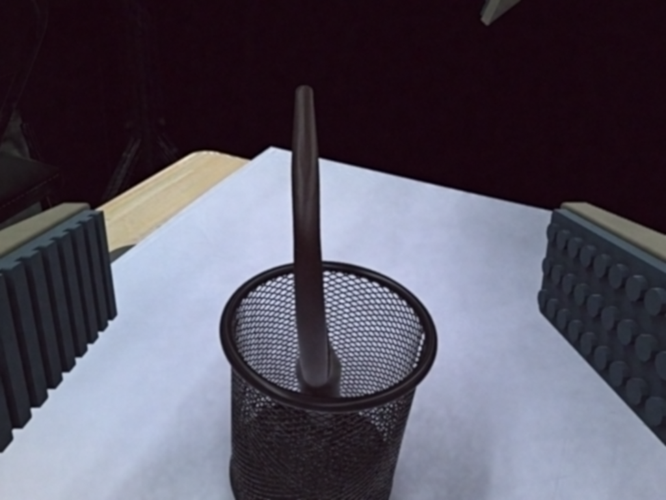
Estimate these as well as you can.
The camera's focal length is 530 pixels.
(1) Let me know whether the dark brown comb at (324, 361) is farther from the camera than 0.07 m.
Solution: yes
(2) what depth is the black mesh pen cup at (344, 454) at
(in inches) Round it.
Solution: 11 in from the camera.
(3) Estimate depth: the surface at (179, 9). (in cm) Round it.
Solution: 144 cm, roughly.
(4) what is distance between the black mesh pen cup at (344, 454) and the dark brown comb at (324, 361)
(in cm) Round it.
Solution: Estimated: 17 cm.
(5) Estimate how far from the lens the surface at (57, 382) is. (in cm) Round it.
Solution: 7 cm, roughly.
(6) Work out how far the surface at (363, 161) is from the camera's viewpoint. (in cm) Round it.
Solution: About 137 cm from the camera.
